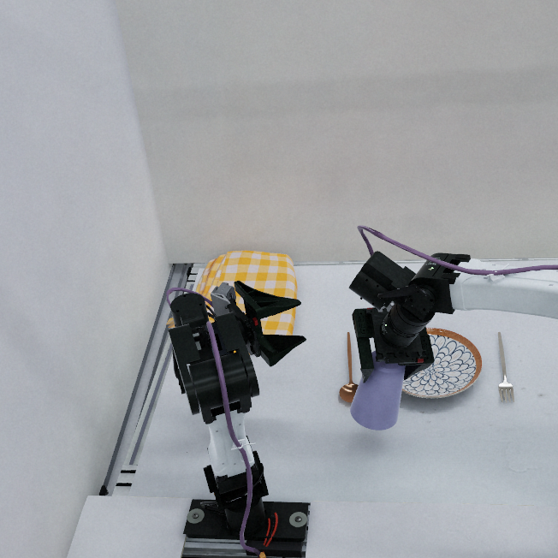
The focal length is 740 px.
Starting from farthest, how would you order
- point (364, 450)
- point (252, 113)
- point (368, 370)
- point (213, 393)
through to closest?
1. point (252, 113)
2. point (364, 450)
3. point (368, 370)
4. point (213, 393)

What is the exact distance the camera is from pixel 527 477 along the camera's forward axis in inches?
48.31

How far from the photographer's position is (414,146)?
5.320ft

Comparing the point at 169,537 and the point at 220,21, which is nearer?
the point at 169,537

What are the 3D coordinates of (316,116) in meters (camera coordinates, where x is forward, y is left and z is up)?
(1.611, -0.081, 0.350)

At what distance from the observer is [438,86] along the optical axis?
153.5cm

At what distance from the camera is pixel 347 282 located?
1.73m

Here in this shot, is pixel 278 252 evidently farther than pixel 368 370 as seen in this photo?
Yes

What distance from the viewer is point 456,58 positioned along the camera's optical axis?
4.907 feet

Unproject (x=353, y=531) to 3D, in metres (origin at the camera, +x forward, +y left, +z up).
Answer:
(1.178, -0.122, -0.409)

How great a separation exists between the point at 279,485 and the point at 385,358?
314 millimetres

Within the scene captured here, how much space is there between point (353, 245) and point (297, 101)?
1.266 feet

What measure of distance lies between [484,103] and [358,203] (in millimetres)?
359

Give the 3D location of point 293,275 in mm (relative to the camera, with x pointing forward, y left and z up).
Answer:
(1704, -33, 8)

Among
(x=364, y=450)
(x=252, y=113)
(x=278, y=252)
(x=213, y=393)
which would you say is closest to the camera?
(x=213, y=393)

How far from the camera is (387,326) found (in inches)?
44.56

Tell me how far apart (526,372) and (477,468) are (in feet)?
0.87

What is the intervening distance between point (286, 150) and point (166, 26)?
0.36 meters

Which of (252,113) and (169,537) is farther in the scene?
(252,113)

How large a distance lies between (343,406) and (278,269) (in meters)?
0.43

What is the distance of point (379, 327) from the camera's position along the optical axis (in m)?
1.17

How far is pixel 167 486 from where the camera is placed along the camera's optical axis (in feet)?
4.28

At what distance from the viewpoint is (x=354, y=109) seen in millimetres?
1589
